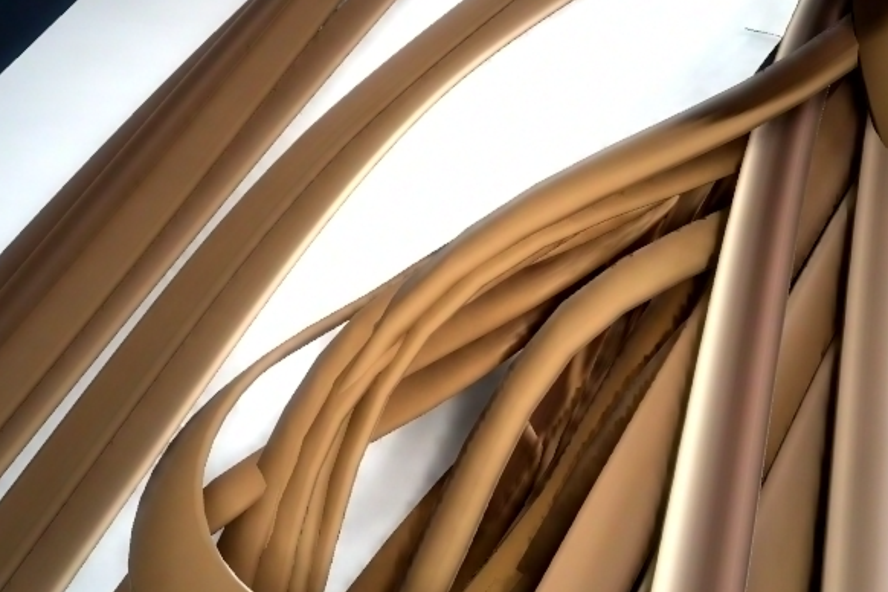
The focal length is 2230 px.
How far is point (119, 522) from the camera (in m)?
0.56
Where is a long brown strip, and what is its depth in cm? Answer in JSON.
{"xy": [775, 80], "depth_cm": 51.7}
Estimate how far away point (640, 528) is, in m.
0.42
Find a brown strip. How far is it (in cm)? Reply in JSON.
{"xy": [196, 283], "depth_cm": 64.5}
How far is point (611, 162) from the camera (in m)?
0.51
